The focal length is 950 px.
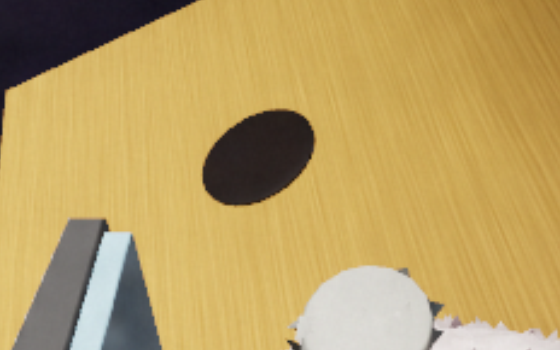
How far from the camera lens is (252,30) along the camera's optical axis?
526 mm

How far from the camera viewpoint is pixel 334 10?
0.505 metres

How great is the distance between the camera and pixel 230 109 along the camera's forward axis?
488mm

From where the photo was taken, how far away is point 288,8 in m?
0.525

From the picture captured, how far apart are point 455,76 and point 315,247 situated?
10.5cm

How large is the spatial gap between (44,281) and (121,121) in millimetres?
427

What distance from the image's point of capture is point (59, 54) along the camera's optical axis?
0.653 m

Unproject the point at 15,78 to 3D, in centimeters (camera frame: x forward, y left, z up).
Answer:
(67.2, 17.8, 6.5)

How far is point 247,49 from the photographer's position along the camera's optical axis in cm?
51.6

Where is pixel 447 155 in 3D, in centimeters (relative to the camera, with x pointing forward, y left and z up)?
(40.2, -7.2, 0.8)

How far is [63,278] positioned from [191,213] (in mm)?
349

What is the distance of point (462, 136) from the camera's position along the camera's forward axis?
0.406m

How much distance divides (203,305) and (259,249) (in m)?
0.034

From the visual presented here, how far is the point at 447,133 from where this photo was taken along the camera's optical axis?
41.1cm

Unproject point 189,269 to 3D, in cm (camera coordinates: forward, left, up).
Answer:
(42.6, 4.0, -4.2)

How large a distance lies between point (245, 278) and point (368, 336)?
0.308 meters

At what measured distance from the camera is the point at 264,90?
48.7 centimetres
